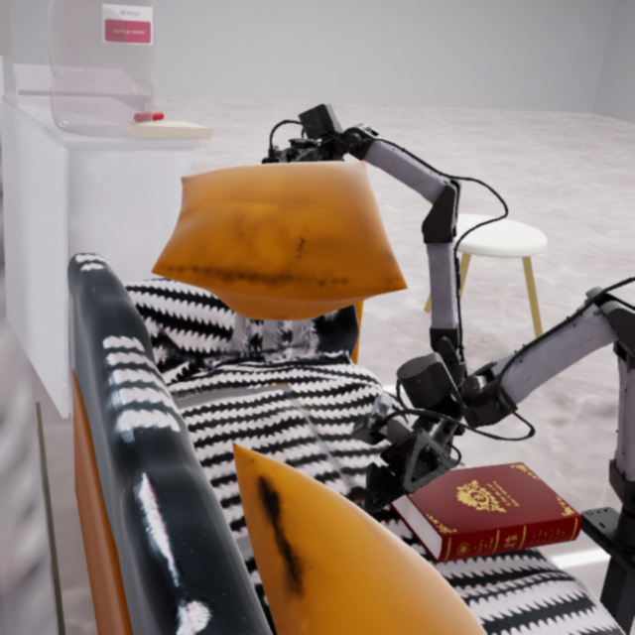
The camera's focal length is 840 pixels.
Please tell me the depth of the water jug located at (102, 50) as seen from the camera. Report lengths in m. 2.07
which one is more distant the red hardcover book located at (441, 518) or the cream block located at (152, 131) cream block
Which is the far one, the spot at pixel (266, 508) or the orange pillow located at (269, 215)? orange pillow located at (269, 215)
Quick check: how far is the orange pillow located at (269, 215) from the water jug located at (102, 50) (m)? 0.97
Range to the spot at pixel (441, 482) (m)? 1.45
